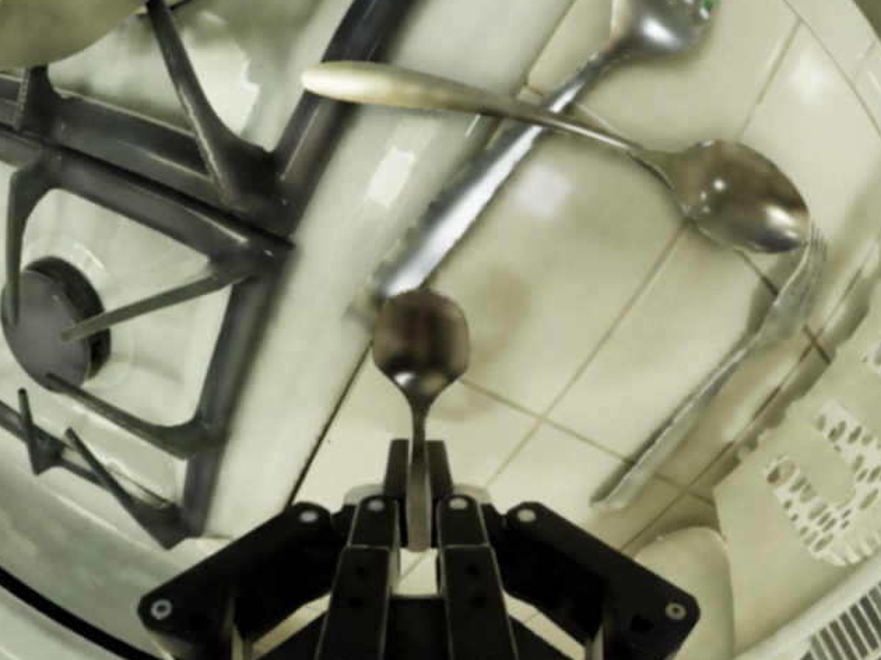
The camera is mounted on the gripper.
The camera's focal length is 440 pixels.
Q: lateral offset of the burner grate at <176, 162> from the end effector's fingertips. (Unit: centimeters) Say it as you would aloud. nine centimetres to the left
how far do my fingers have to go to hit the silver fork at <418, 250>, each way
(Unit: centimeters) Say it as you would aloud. zero centimetres to the right, eight centimetres up and one centimetre forward
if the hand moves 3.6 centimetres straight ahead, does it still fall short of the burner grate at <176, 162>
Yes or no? no
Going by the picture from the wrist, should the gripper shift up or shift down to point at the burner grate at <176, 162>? up
